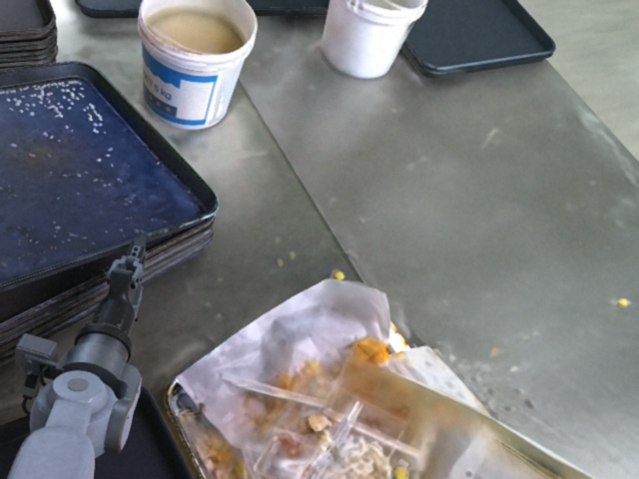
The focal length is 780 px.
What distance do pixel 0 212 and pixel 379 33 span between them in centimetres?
83.9

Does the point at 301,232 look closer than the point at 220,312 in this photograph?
No

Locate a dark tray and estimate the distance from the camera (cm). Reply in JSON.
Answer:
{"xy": [58, 325], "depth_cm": 109.8}

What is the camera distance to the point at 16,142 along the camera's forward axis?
46.05 inches

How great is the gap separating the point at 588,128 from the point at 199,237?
1.002 m

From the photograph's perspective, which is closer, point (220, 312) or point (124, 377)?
point (124, 377)

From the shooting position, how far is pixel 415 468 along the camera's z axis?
1.063 metres

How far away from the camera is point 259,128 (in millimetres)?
1505

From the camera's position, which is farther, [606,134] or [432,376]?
[606,134]

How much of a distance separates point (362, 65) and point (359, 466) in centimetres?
89.0

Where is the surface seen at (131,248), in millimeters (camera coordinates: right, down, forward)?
(-252, 13, 1051)

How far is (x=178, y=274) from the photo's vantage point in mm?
1253

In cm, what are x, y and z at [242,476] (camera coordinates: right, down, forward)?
(-10.5, 32.1, 106.3)

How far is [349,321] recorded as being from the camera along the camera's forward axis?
1.195 meters

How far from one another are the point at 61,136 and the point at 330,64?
0.662 m

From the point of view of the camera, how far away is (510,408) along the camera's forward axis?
4.115ft

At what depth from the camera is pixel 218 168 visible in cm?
141.6

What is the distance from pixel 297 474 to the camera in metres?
1.049

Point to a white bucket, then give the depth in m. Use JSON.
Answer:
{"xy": [209, 38], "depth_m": 1.428}
